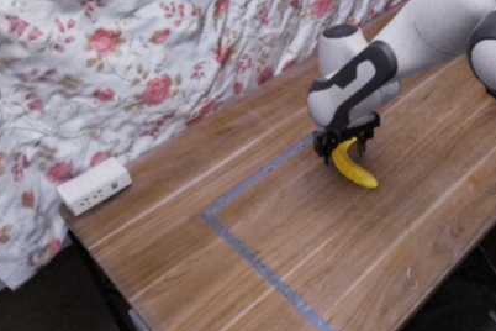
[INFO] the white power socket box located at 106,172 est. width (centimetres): 8.2
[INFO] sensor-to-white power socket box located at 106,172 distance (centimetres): 117.1
